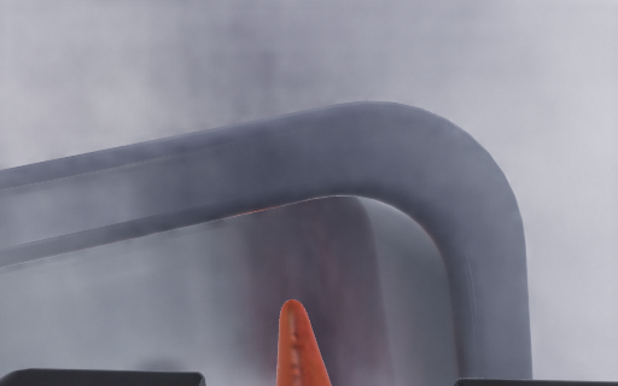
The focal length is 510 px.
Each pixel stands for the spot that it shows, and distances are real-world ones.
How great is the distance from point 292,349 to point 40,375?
85 mm

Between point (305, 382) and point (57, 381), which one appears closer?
point (57, 381)

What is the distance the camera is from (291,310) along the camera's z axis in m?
0.126

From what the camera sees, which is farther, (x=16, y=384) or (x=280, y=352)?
(x=280, y=352)

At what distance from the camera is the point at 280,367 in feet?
0.423

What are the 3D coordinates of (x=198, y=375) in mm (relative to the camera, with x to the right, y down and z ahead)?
(-10, 17, 47)

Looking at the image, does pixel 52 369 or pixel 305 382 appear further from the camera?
pixel 305 382

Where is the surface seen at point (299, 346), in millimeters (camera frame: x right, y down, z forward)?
(-2, 38, 125)

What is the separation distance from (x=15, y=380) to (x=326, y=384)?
0.306 ft

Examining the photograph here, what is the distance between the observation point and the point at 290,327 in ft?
0.411

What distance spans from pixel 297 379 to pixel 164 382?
8.5 centimetres

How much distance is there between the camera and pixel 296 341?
0.125 m

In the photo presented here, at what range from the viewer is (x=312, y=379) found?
125 mm

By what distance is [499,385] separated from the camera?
0.046m

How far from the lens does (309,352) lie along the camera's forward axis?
0.126 m

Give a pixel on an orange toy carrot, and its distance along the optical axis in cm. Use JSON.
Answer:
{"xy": [303, 372], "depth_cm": 12.5}

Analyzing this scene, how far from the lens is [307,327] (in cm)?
12.6
